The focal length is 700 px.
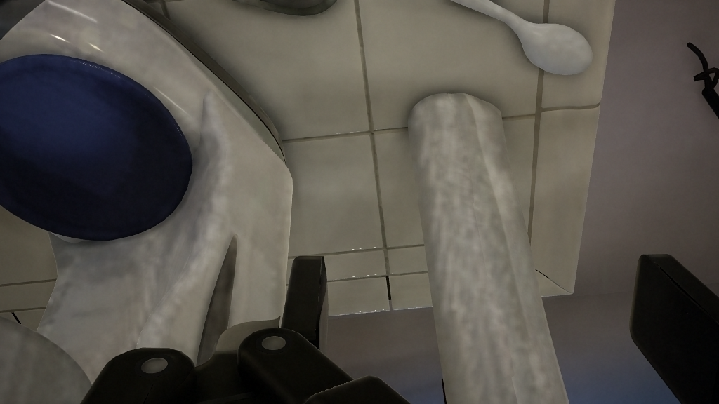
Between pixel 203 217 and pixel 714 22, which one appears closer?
pixel 203 217

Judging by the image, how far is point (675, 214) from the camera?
1.78m

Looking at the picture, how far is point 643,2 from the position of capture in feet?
4.59

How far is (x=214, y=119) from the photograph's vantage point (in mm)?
400

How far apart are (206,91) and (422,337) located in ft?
5.78

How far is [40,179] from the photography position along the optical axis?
42.1cm

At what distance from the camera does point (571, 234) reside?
537 mm

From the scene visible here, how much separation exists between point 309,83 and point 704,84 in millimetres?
1327

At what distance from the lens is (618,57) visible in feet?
4.85

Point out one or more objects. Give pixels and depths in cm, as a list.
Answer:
- whitish tube roll [497, 346]: 30.0 cm
- white spoon [557, 51]: 42.2 cm

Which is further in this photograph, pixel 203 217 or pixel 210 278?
pixel 203 217

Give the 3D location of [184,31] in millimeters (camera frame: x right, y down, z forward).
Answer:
(-105, -102, 420)

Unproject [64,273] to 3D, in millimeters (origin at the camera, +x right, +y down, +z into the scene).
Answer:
(-189, 46, 451)

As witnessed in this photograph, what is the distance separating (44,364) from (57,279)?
20.5 cm

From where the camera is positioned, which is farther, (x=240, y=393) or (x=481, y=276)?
(x=481, y=276)

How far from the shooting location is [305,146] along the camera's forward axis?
1.569ft

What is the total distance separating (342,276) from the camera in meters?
0.56

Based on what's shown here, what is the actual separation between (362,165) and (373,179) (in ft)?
0.05
